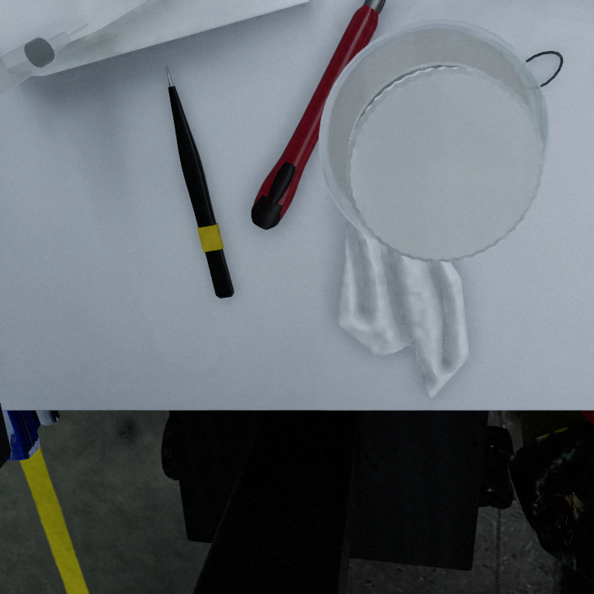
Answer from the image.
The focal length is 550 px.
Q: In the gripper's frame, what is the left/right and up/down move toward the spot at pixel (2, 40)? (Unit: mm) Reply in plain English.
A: Roughly 146 mm to the left and 66 mm up.
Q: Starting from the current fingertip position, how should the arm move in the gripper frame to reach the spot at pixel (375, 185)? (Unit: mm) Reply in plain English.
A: Go 16 mm to the right, 19 mm up and 47 mm forward.
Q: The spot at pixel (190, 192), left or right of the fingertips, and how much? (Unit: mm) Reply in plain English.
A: Something like 61 mm to the left.
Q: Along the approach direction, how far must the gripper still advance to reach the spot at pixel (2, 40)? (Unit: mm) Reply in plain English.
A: Around 231 mm forward.
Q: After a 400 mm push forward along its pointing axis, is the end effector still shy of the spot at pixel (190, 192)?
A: No
